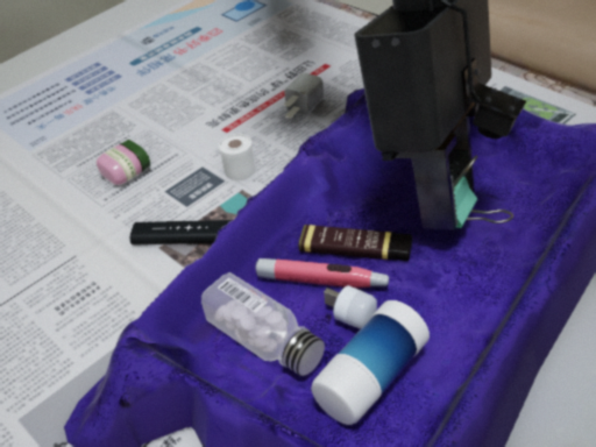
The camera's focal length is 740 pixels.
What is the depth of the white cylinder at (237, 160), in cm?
61.7
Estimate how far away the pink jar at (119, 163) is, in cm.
66.0
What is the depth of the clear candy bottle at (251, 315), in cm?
49.8
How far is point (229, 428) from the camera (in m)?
0.42
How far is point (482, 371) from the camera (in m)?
0.42
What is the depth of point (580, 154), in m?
0.57
